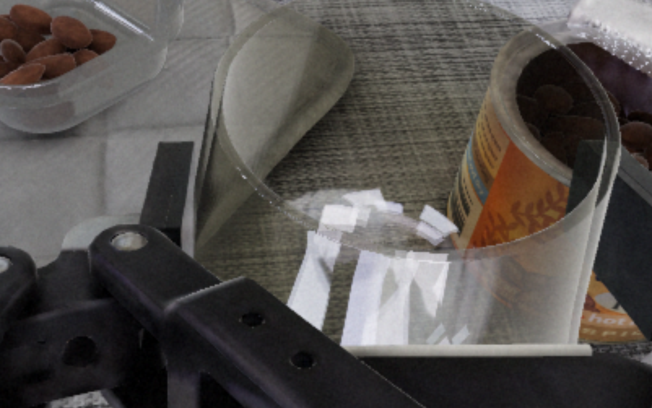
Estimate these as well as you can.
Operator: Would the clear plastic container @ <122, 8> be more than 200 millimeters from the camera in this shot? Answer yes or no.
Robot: Yes
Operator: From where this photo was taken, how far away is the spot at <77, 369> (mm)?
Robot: About 115 millimeters
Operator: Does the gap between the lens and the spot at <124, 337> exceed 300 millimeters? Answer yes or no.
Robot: No
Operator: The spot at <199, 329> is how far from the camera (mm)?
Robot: About 93 millimeters
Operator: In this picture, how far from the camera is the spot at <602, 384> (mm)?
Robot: About 100 millimeters
